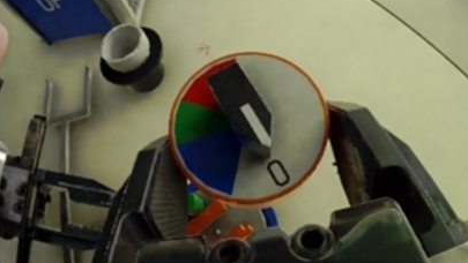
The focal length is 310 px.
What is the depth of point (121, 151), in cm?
22.2
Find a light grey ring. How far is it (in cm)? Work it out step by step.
Position in the image: (123, 53)
Edge pixels: (109, 64), (143, 31)
Size in the image = √((143 - 109)² + (64 - 31)²) = 47 px
Physical size ≈ 3.2 cm
Depth = focal length · physical size / size in the image = 310 · 3.2 / 47 = 21.1 cm
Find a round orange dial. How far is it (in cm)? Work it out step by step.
Position in the image: (229, 138)
Edge pixels: (181, 87), (316, 168)
Size in the image = √((316 - 181)² + (168 - 87)²) = 157 px
Physical size ≈ 5.0 cm
Depth = focal length · physical size / size in the image = 310 · 5.0 / 157 = 9.9 cm
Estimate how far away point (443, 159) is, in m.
0.177
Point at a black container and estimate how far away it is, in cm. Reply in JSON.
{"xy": [139, 79], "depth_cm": 20.4}
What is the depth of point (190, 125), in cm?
9.7
